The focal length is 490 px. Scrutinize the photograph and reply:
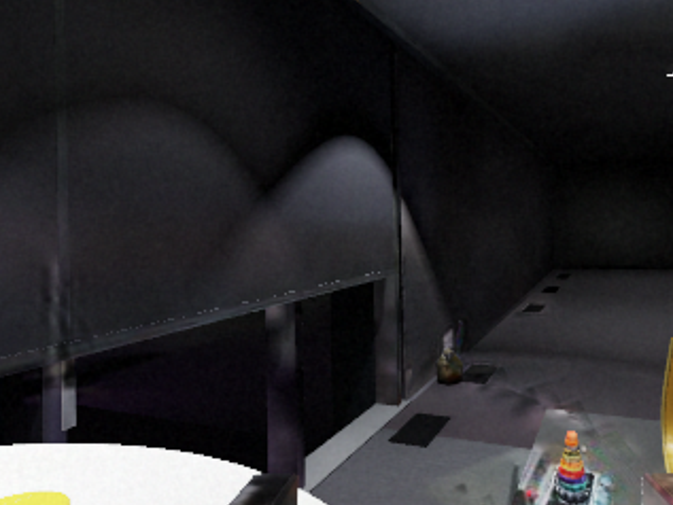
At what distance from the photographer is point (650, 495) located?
69mm

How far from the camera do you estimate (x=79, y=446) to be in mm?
576

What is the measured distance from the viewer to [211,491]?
0.45 m

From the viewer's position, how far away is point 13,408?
156.0cm

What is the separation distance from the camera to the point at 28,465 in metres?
0.54

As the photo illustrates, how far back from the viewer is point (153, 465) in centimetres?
50.9

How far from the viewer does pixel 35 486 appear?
1.615 feet

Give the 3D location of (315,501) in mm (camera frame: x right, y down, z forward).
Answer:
(-7, 191, 408)

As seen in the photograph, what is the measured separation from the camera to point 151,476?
487mm

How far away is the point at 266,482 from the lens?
81 millimetres
